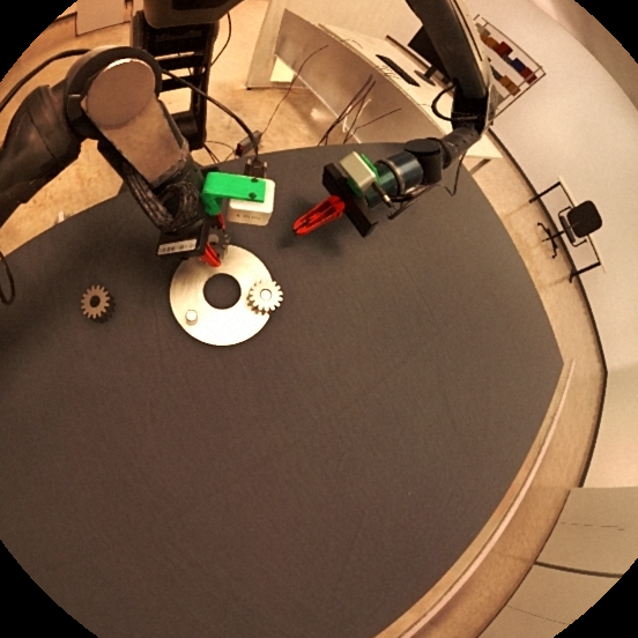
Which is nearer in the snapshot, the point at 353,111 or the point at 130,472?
the point at 130,472

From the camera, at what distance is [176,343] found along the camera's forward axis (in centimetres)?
30.4

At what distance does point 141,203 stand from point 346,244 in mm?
338

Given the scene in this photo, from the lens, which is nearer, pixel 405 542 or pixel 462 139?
pixel 405 542

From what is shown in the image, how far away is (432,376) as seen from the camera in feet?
1.43

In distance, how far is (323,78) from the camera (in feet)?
4.00

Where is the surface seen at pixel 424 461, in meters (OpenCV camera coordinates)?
(0.173, 0.238, 0.389)

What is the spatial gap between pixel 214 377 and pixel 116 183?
5.106ft

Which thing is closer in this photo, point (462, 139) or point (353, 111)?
point (462, 139)

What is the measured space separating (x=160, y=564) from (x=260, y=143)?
79.58 inches

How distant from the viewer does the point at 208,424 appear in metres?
0.29

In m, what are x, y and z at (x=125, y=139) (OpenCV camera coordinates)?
(-0.121, -0.109, 0.113)

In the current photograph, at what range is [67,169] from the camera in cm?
99.9

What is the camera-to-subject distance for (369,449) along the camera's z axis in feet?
1.18

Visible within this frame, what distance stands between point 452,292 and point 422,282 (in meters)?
0.09

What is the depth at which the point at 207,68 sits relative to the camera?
39.0 centimetres

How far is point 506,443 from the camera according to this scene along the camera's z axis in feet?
1.57

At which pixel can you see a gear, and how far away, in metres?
(103, 302), 0.256 metres
